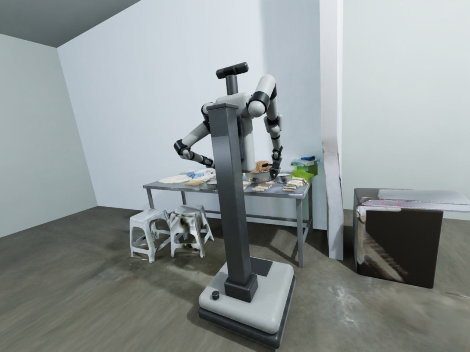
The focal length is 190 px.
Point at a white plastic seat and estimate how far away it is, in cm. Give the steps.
Pixel: (194, 224)
Opposite edges: (192, 205), (192, 248)
Size in pixels = 248 - 205 = 43 px
Actual size ~ 41.6 cm
Distance from the camera = focal length * actual size / size in pixels = 190 * 41.6 / 43 = 183.8 cm
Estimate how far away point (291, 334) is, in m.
1.061
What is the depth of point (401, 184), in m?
2.200
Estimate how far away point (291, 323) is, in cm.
112.3
